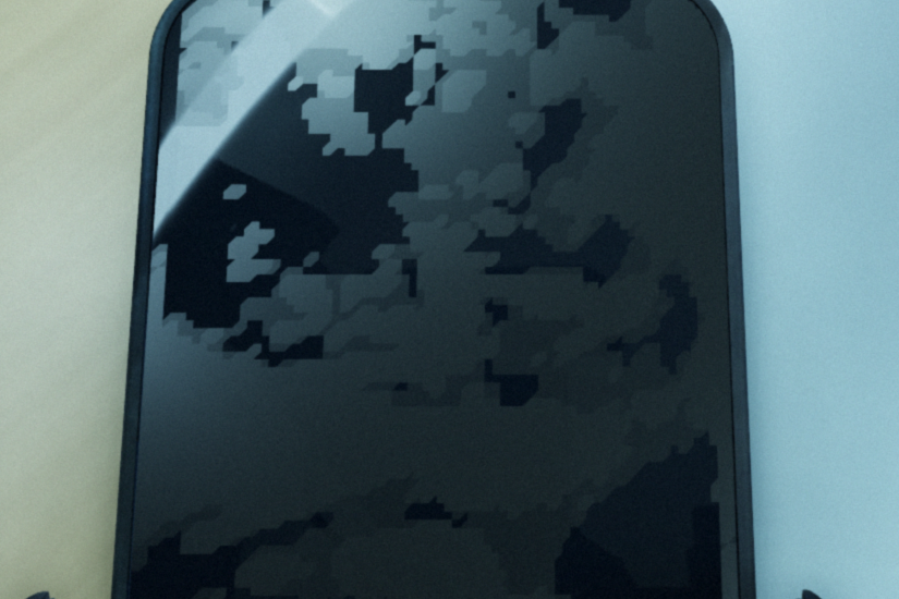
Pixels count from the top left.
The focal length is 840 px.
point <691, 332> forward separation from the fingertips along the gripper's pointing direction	0.02 m
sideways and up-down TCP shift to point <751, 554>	0.04 m right / 0.01 m up
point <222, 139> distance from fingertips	0.07 m
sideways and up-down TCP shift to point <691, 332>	0.03 m right / 0.03 m up
